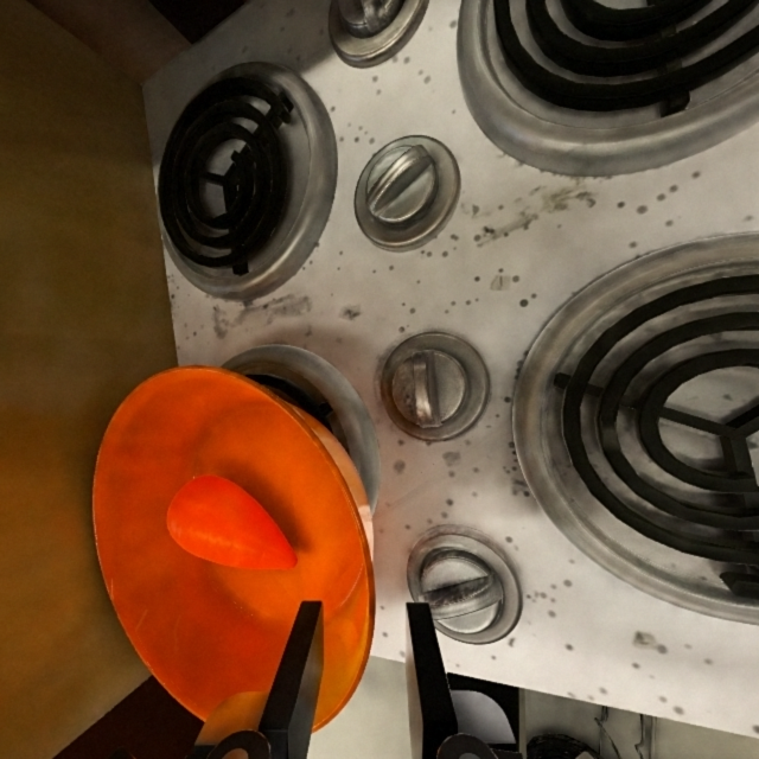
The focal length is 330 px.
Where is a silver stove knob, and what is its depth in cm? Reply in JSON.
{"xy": [446, 575], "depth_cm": 15.0}
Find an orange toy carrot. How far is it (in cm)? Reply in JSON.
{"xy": [203, 518], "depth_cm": 15.3}
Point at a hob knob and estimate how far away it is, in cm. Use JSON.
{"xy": [404, 171], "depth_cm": 14.2}
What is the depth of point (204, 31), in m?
0.21
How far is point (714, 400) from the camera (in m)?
0.11
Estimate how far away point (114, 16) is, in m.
0.19
